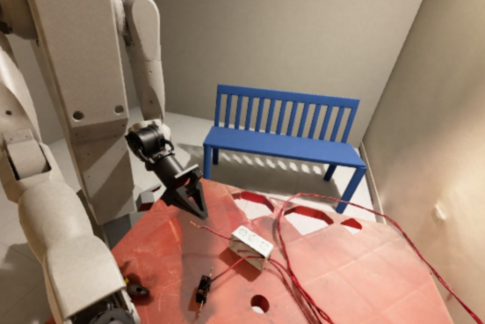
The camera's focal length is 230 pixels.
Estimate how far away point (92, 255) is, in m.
0.385
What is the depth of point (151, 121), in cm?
56.9
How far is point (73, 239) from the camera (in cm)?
40.0
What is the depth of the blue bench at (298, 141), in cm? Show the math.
Actual size ≈ 126.1 cm
Edge pixels: (210, 127), (355, 150)
Size in pixels = √((355 - 210)² + (150 - 127)²) = 147 px
Distance from the camera = focal length × actual size / size in pixels = 230 × 126.1 / 147 = 197.3 cm
